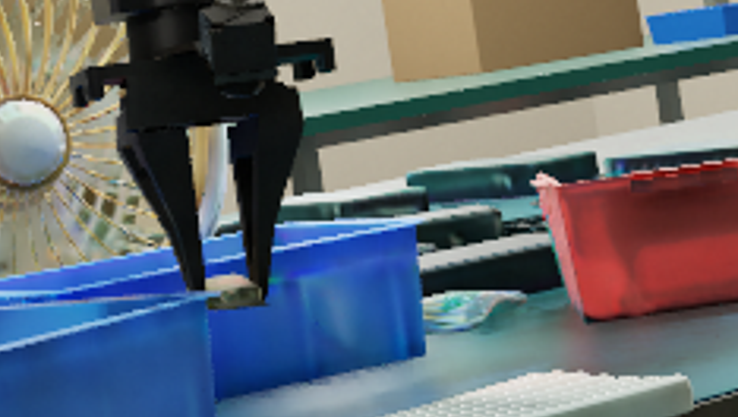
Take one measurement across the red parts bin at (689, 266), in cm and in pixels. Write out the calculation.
Actual size ≈ 6.8 cm
Edge pixels: (672, 167), (695, 309)
Size in pixels = sqrt((695 - 672)^2 + (309 - 167)^2) = 144 px
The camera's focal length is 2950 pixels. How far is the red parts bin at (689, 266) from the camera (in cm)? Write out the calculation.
Depth = focal length * actual size / size in pixels = 2950 * 6.8 / 144 = 139.3 cm
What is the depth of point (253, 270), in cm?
120.8
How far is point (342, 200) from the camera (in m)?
2.106
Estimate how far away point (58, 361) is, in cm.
107.3
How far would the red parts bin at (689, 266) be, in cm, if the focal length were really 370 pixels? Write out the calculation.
Depth = focal length * actual size / size in pixels = 370 * 6.8 / 144 = 17.5 cm
